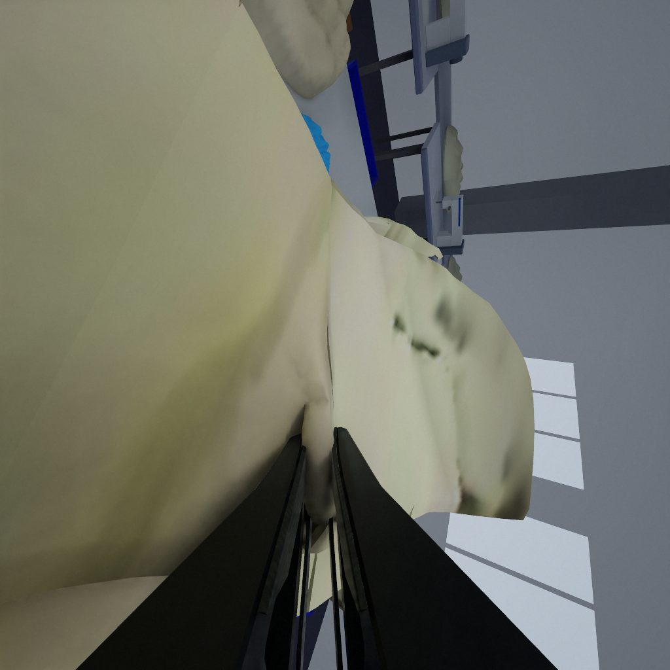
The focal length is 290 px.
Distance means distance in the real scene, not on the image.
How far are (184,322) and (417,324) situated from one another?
174 mm

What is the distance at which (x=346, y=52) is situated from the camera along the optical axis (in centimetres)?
76.9

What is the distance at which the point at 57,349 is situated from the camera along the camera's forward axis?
0.157 ft

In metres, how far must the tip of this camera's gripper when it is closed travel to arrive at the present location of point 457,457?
0.153

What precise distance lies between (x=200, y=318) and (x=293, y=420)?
4.1 centimetres

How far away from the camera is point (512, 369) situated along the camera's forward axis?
0.259 m

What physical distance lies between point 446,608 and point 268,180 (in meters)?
0.119

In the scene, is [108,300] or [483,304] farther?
[483,304]

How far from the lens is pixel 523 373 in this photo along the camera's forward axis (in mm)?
269

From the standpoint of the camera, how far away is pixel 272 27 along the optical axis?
61.4 centimetres

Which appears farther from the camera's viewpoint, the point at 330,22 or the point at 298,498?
the point at 330,22

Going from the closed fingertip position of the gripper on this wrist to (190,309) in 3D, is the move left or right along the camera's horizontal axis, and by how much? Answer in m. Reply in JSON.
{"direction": "left", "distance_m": 0.030}

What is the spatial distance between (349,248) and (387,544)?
148mm

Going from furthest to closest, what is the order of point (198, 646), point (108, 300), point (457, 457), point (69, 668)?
point (457, 457)
point (69, 668)
point (108, 300)
point (198, 646)

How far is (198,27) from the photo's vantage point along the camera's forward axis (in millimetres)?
86

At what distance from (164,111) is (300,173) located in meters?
0.065

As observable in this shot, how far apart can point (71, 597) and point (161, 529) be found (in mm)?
49

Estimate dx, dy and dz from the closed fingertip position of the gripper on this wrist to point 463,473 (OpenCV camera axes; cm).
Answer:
(9.7, 6.2, 10.9)

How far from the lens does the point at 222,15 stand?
96 millimetres

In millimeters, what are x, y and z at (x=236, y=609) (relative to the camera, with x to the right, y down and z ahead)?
(-12, 34, 35)

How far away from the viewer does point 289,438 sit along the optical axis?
0.286 ft

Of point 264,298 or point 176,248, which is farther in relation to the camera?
point 264,298

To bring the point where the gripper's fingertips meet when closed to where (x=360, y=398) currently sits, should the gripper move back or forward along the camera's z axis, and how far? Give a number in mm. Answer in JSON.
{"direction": "forward", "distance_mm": 32}

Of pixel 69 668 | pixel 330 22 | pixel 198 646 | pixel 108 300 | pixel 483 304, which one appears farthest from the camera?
pixel 330 22

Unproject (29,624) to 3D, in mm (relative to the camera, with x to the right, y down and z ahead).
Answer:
(-76, 72, 71)

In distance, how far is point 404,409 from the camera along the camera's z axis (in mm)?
171

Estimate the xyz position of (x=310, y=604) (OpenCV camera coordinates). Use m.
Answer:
(-0.014, 0.149, 0.158)
